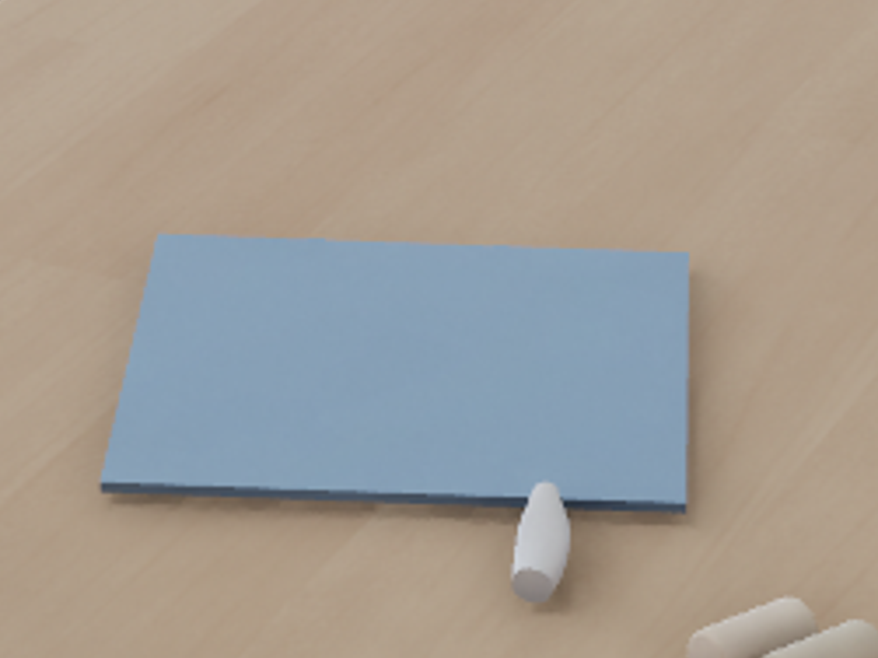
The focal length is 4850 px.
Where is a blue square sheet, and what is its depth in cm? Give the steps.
Pixel: (320, 418)
Edge pixels: (129, 363), (685, 382)
Apparent size = √((685 − 129)² + (382 − 363)²) = 556 px
Physical size ≈ 7.6 cm
Distance = focal length × physical size / apparent size = 4850 × 7.6 / 556 = 66.3 cm
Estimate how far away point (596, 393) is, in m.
0.654
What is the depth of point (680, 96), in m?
0.749
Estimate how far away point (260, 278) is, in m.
0.682
